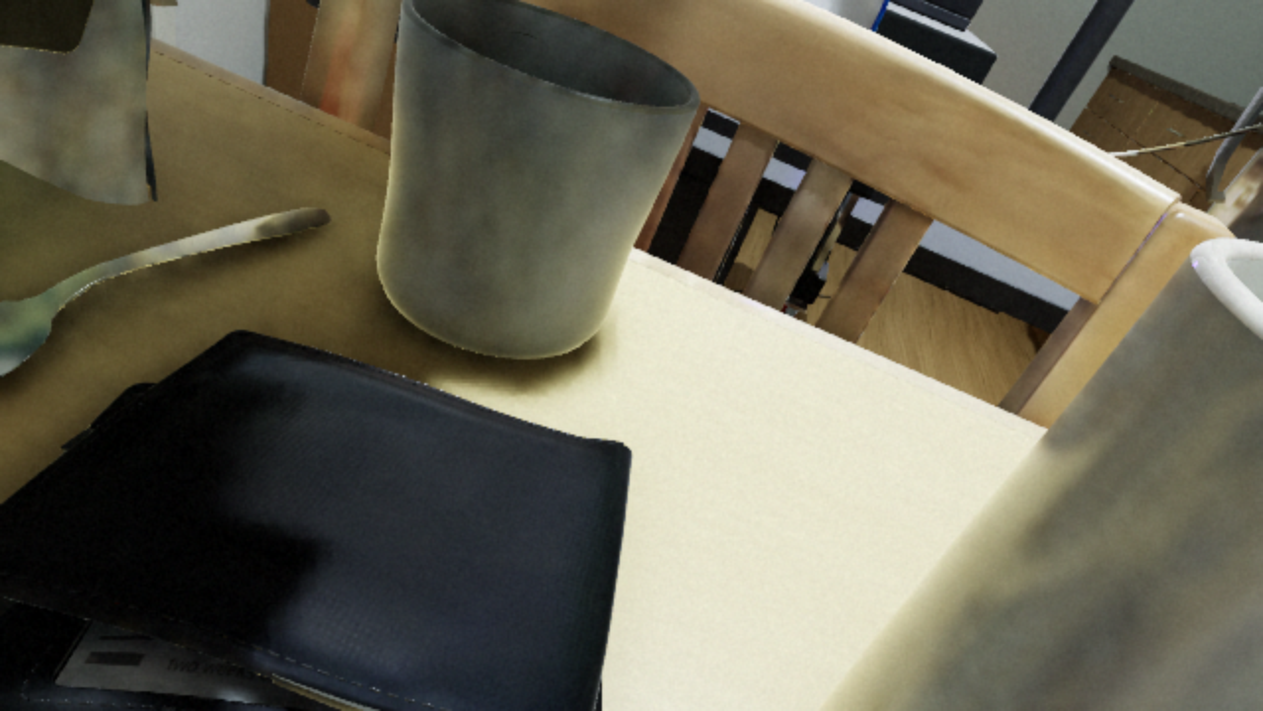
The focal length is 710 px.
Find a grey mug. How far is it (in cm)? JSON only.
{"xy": [541, 143], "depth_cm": 18.1}
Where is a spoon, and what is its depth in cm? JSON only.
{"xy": [26, 338], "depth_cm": 16.7}
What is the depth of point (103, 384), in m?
0.17
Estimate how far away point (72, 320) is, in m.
0.18
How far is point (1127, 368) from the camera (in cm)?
8.0
